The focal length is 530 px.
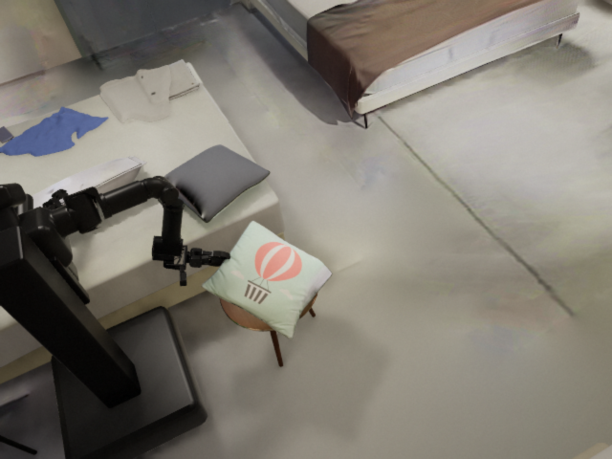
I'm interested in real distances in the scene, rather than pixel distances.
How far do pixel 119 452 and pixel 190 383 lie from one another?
38.2 centimetres

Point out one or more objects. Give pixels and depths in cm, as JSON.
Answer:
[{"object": "balloon print cushion", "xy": [263, 280], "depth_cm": 218.0}, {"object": "loose beige garment", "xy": [153, 104], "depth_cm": 313.4}]

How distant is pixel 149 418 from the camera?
2.188 meters

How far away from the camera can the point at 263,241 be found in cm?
230.0

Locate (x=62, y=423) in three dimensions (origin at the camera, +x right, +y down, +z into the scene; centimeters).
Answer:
(-102.8, 81.8, 222.5)

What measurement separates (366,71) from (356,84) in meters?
0.106

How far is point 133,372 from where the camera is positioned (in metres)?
2.273

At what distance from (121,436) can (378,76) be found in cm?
247.5

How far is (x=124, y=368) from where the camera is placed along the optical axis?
2.152 meters

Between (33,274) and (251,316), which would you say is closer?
(33,274)

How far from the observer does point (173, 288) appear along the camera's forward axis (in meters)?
2.634

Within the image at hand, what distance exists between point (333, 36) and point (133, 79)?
131.8 centimetres

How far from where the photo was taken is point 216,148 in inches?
104.92

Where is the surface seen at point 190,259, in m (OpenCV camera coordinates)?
(-0.482, 0.126, 2.205)

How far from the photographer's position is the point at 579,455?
6.220 ft

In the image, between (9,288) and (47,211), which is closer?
(9,288)

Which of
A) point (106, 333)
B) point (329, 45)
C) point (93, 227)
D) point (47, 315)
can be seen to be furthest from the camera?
point (329, 45)

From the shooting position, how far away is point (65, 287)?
1.820m
